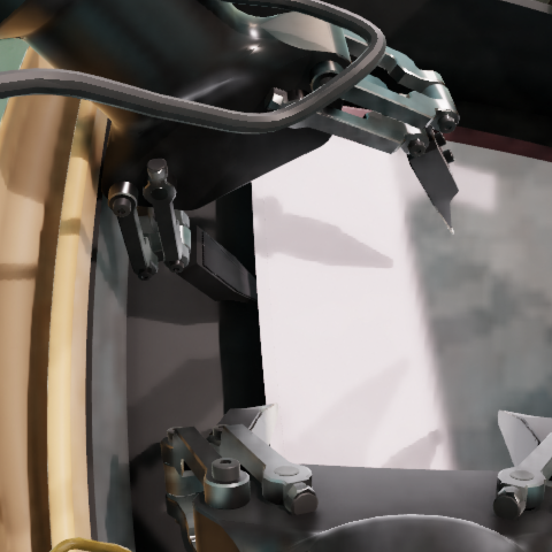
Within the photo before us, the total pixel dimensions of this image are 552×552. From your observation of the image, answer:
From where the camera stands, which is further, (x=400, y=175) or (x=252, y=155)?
(x=400, y=175)

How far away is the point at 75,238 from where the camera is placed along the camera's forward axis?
0.161 m

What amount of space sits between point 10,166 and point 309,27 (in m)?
0.113

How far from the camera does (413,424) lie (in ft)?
0.791

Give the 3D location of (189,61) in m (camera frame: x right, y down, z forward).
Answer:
(-0.024, -0.056, 0.144)

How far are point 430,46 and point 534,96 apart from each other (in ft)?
0.320

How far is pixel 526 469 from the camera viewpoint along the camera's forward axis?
0.379 feet

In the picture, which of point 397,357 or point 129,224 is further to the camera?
point 397,357

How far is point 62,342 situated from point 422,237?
19.6 centimetres

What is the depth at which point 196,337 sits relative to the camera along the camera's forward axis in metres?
0.278

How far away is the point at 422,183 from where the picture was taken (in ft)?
0.669

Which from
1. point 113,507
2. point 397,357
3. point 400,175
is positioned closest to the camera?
point 113,507

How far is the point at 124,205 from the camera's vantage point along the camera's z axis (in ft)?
0.602

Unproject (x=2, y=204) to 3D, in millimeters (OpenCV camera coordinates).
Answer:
(-95, -26, 185)

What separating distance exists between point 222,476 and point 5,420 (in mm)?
84

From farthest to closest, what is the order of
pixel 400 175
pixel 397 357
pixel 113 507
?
1. pixel 400 175
2. pixel 397 357
3. pixel 113 507

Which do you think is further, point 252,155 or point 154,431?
point 154,431

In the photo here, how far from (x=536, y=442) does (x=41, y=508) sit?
0.152 m

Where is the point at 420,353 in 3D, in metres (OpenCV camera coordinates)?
(0.066, 0.035, 0.258)

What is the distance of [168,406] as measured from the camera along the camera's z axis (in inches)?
10.26

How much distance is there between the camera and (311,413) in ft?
0.766

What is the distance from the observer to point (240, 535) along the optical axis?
0.345 feet

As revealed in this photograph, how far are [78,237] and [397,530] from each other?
0.122 meters
